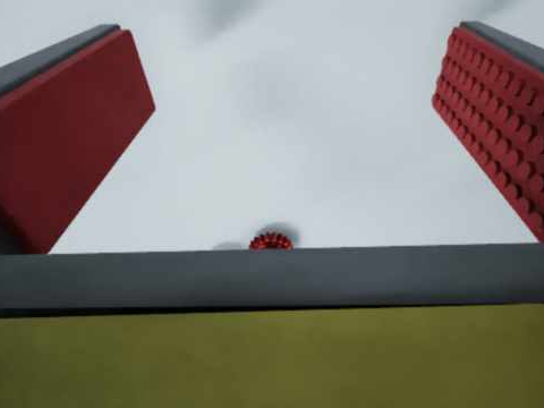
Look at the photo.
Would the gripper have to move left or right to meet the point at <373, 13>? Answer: Right.
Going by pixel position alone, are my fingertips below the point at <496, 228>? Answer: No.
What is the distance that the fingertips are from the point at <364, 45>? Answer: 3.7 centimeters.
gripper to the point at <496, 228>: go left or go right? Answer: Right.
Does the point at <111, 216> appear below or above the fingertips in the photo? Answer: Below.
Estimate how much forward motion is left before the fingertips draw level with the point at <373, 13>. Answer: 2.5 centimeters.
